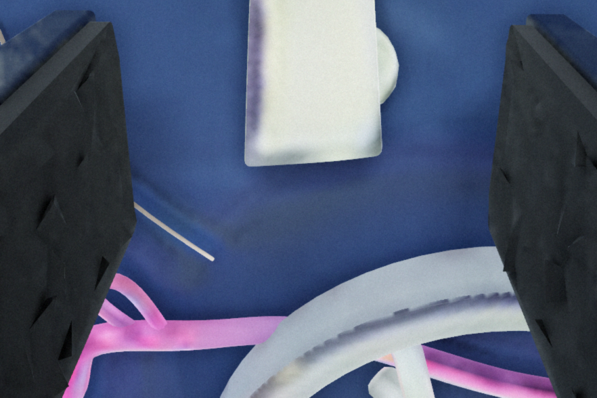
Reaching the thin beige strip at x=154, y=220 means the fingers travel 1 in left, 1 in down and 1 in forward.
The alignment correction needed for point x=81, y=376 in the gripper's own frame is 1 in left and 2 in down.
Relative to the gripper, the pink wavy strand at x=229, y=332 is on the left.
